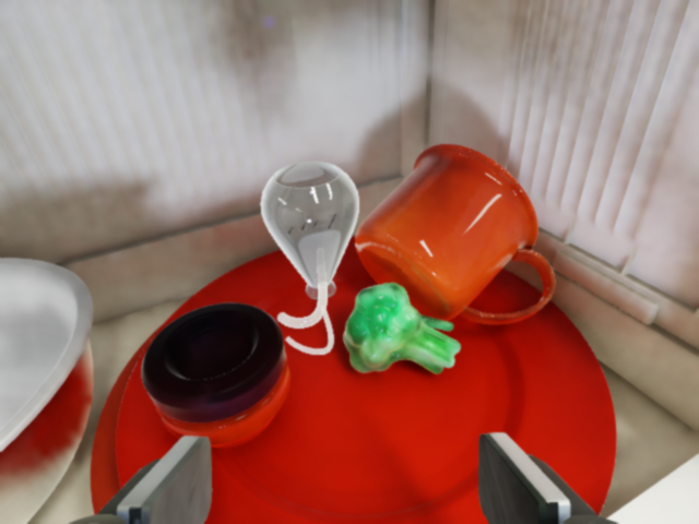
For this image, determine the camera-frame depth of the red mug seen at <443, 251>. 212 mm
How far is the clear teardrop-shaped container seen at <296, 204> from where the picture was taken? 240 mm
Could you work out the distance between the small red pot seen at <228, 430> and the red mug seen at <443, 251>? 132 mm
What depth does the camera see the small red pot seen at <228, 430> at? 186 mm
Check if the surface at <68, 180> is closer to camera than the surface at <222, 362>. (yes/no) no
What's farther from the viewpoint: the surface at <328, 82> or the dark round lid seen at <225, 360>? the surface at <328, 82>
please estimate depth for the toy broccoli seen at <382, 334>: 211 mm
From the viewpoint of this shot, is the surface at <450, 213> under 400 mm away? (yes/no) yes
